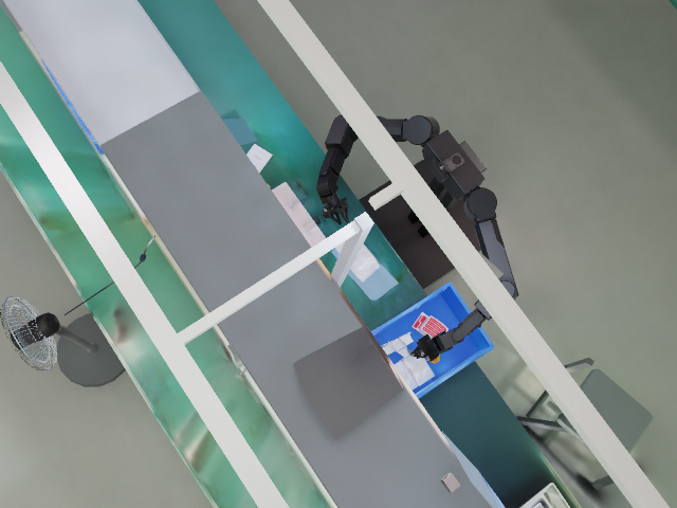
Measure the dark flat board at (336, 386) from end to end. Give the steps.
Real size ≈ 31.1 cm
Edge pixels: (311, 404), (384, 355)
Size in pixels = sqrt((384 - 311)^2 + (404 - 355)^2) = 88 px
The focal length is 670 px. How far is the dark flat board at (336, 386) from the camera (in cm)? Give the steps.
Depth = focal length * real size / size in pixels = 670 * 31.1 / 88 = 236.8 cm
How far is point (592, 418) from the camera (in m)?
1.64
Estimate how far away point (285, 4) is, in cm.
185.5
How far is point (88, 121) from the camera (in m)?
2.51
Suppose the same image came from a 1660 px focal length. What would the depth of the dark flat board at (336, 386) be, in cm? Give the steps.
Depth = focal length * real size / size in pixels = 1660 * 31.1 / 88 = 586.7 cm
